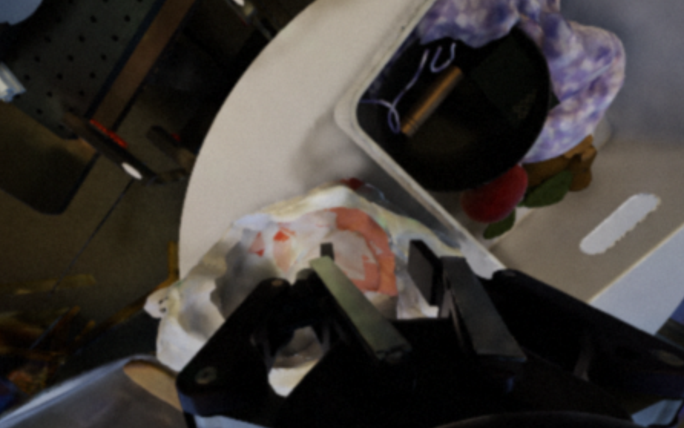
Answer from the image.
Q1. I want to know how far point (57, 256) is from the camera.
A1. 106.9cm

Q2. I want to know how far point (539, 348) is from the camera.
A2. 11.0cm

Q3. I want to know how far point (543, 134) is from the camera.
A3. 35.9cm

